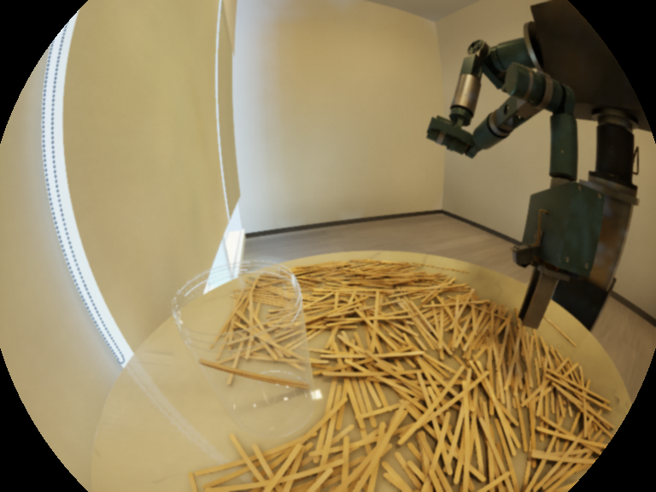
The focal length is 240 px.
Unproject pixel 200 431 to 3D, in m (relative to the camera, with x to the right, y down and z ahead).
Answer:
(-0.140, 0.204, 0.176)

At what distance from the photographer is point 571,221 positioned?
0.436 ft

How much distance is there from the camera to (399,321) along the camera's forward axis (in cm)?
35.1

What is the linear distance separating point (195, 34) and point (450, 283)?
132.4cm

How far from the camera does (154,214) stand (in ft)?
1.482

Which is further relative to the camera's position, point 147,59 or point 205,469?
point 147,59

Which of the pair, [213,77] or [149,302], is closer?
[149,302]

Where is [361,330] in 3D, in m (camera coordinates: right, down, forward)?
(0.051, 0.127, 0.340)

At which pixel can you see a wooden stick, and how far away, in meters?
(506, 431), 0.142 meters

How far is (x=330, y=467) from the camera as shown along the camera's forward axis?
0.471ft

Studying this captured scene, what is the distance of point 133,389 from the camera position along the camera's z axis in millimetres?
204

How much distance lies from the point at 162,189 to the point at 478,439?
77.4cm

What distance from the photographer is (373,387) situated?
0.242 meters

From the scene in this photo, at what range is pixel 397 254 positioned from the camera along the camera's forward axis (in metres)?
0.583

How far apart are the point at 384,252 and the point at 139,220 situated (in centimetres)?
58.2

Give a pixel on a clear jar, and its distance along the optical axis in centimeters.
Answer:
(239, 336), 12.5 centimeters

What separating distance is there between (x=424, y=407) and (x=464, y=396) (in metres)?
0.048

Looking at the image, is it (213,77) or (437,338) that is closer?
(437,338)

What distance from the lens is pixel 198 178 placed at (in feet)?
2.897
